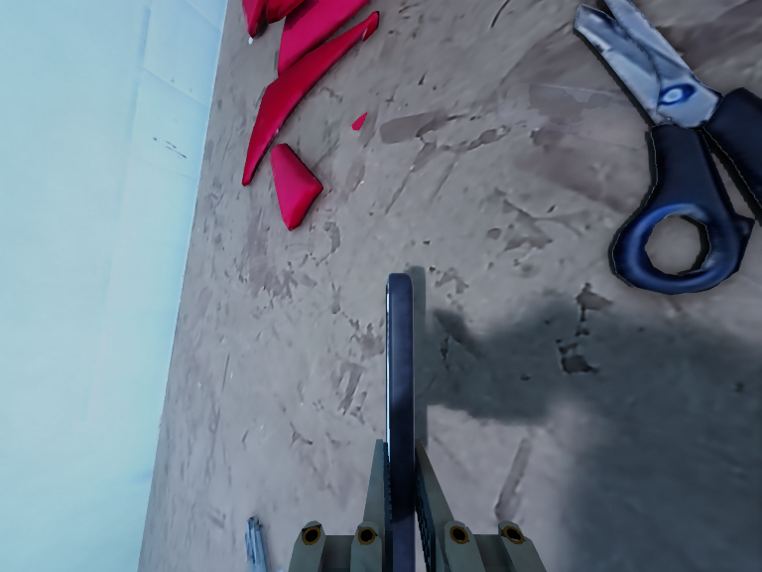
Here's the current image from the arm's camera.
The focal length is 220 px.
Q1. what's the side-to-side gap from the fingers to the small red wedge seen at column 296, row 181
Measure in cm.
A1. 13.5cm left, approximately.

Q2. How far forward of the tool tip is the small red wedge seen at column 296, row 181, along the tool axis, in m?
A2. The small red wedge seen at column 296, row 181 is 0.175m ahead.

